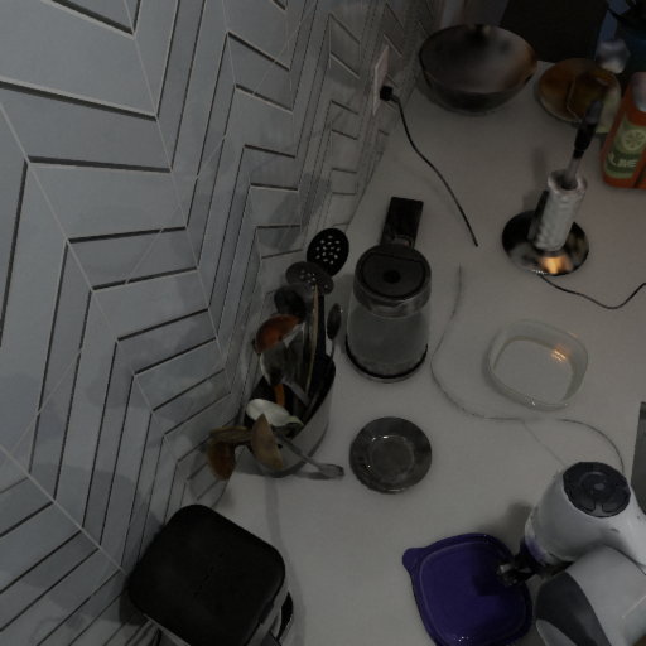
<question>Where along the depth axis is the spot at (573, 481), counting from the camera, in inches?</question>
<answer>The estimated depth of the spot at (573, 481) from the camera is 29.7 inches.</answer>
<question>Between the paper towel holder at pixel (572, 254) and the glass kettle at pixel (395, 303), how far is it, in inches?</question>
<answer>In the real scene, the glass kettle at pixel (395, 303) and the paper towel holder at pixel (572, 254) are separated by 20.9 inches, point to point.</answer>
<question>does the open clear lunch box at pixel (525, 348) sit closer to the lens than the black slotted spoon at pixel (316, 242) does
Write 1 for yes and 0 for no.</question>
<answer>0</answer>
<question>Compute the depth of the paper towel holder at pixel (572, 254) in camera coordinates. (Unit: inches)</question>
<answer>The paper towel holder at pixel (572, 254) lies at roughly 55.3 inches from the camera.</answer>
<question>I need to know if the spot at (205, 361) is closer than 27 inches to the camera. Write 1 for yes and 0 for no.</question>
<answer>0</answer>
<question>I'd like the distance from the camera to the glass kettle at pixel (395, 303). (Unit: inches)</question>
<answer>The glass kettle at pixel (395, 303) appears at a camera distance of 42.3 inches.</answer>
<question>Do you think the spot at (157, 305) or the spot at (468, 87) is closer to the camera?</question>
<answer>Of the spot at (468, 87) and the spot at (157, 305), the one nearer the lens is the spot at (157, 305).</answer>
<question>In the actual world, the open clear lunch box at pixel (525, 348) is how far from the black slotted spoon at pixel (316, 242), in inches?</question>
<answer>Taking depth into account, the open clear lunch box at pixel (525, 348) and the black slotted spoon at pixel (316, 242) are 19.4 inches apart.</answer>
